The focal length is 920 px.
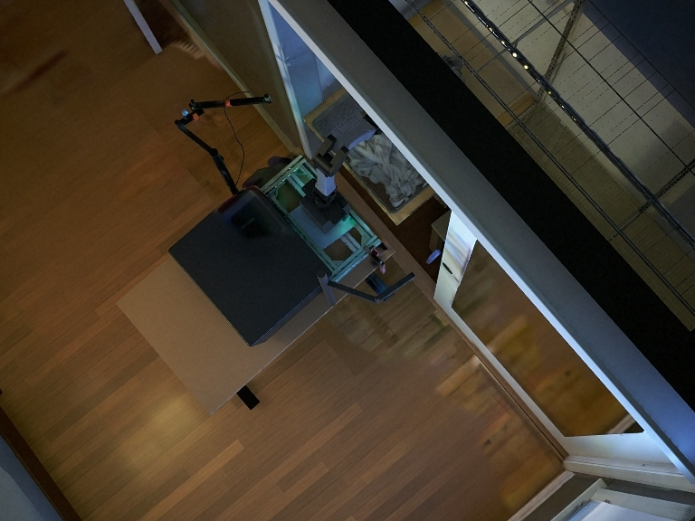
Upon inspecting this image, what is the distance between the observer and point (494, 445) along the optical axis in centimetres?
440.9

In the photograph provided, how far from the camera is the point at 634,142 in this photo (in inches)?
127.81

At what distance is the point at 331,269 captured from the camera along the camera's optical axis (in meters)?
3.717

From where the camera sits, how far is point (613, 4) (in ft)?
8.986

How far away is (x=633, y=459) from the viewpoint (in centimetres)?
317.0

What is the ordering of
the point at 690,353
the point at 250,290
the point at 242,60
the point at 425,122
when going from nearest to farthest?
the point at 690,353 < the point at 425,122 < the point at 250,290 < the point at 242,60

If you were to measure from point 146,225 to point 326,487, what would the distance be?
5.261 feet

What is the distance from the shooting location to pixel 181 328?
373.6 cm

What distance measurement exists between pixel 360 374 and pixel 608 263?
2.531 metres

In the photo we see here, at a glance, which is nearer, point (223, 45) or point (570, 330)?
point (570, 330)

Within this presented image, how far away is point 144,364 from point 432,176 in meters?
2.511

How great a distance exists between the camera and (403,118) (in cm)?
242.4

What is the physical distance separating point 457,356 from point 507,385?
0.276 meters

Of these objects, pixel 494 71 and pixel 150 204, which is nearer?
pixel 494 71

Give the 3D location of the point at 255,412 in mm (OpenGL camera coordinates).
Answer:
(-450, -747, -4497)

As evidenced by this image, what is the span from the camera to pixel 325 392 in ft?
14.765

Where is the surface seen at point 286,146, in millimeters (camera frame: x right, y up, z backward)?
(-317, 588, -4756)

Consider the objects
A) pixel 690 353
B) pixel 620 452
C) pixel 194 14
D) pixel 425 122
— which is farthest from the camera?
pixel 194 14

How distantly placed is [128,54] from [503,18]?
2286mm

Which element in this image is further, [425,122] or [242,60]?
[242,60]

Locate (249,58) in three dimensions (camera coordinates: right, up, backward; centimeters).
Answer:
(-42.9, 88.4, -401.2)

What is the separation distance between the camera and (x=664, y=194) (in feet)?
10.684

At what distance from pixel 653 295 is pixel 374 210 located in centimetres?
267.4
